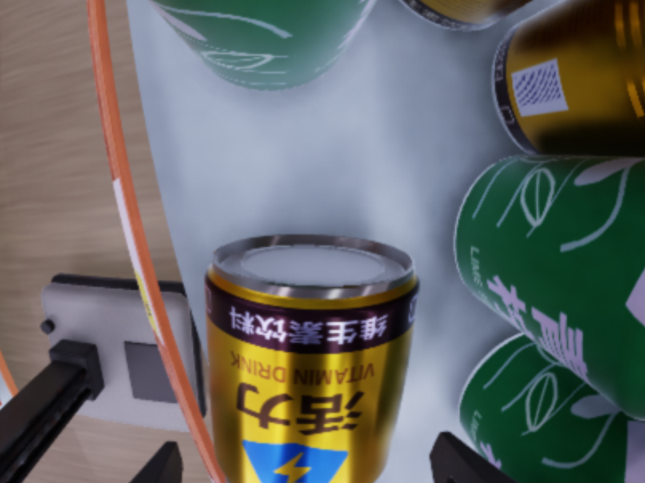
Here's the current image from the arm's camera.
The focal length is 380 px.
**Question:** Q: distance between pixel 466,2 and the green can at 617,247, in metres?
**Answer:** approximately 0.091 m

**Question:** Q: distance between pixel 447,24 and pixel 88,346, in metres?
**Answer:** approximately 1.128 m

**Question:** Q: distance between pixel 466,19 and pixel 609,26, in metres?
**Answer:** approximately 0.060 m

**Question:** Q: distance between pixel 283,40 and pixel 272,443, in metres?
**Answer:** approximately 0.101 m

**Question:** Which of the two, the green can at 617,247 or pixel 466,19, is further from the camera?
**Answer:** pixel 466,19

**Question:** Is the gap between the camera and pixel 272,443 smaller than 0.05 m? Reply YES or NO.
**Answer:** NO

